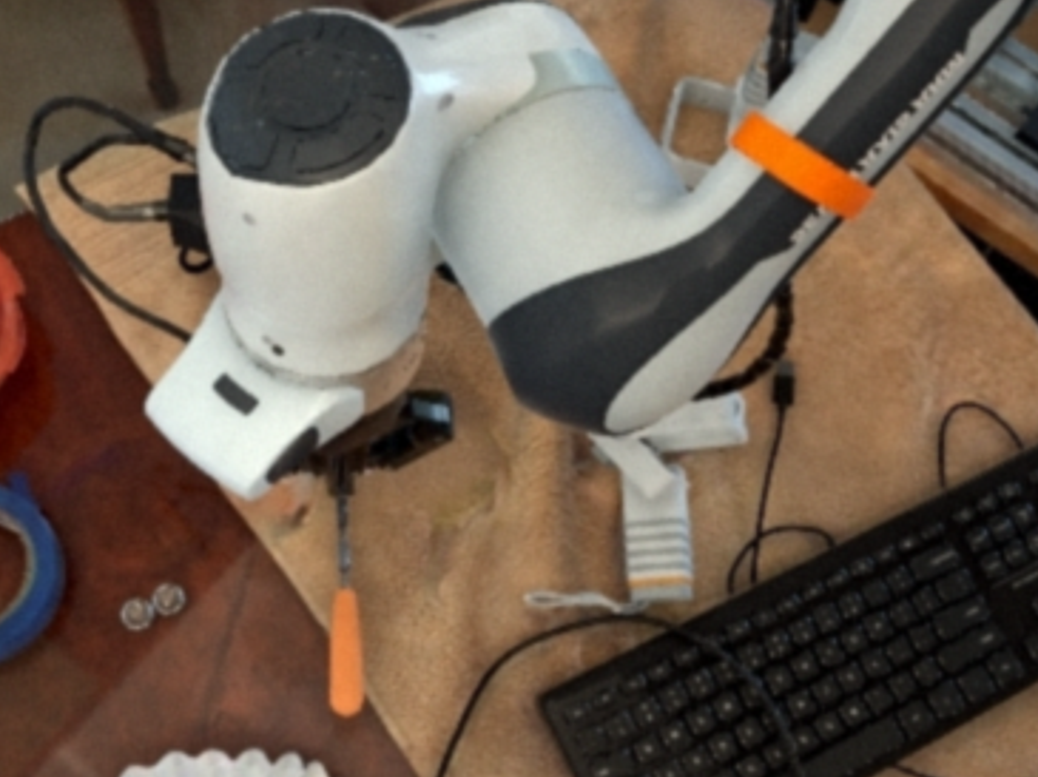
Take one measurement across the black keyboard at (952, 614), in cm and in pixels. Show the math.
Real size ≈ 13.6 cm
Endpoints: (894, 512), (1002, 702)
Size in the image = √((1002 − 894)² + (702 − 512)²) = 219 px
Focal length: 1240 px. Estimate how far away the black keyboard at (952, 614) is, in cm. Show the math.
Depth = focal length × real size ÷ size in the image = 1240 × 13.6 ÷ 219 = 77.0 cm
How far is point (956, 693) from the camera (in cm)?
77.0
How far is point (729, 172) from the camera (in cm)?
42.6
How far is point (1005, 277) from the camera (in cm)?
103.3
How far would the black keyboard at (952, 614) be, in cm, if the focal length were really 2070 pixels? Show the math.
Depth = focal length × real size ÷ size in the image = 2070 × 13.6 ÷ 219 = 128.5 cm
